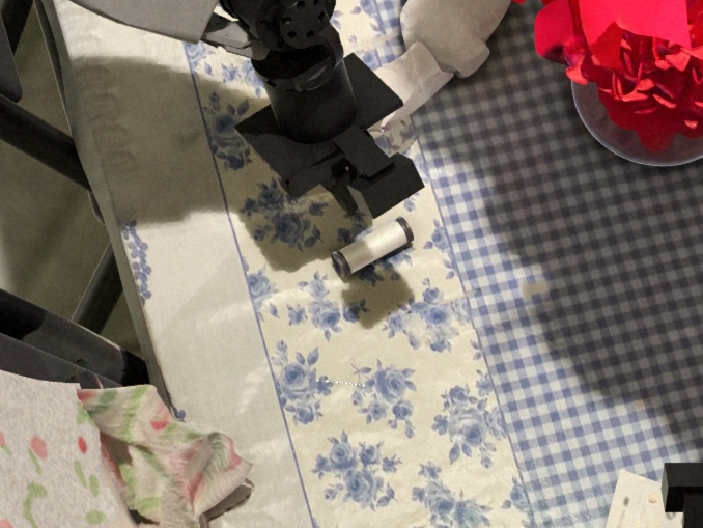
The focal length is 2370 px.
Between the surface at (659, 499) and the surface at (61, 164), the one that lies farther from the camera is the surface at (61, 164).
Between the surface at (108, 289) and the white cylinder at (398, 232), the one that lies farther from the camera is the surface at (108, 289).
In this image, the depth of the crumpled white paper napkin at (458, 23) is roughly 1.79 metres.
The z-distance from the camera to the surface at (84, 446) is 1.67 metres.
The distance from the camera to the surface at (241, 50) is 1.56 metres.
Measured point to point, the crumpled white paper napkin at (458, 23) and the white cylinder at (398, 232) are 0.17 metres apart.
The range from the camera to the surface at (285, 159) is 1.63 metres.
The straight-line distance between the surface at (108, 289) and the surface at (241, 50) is 0.74 metres.
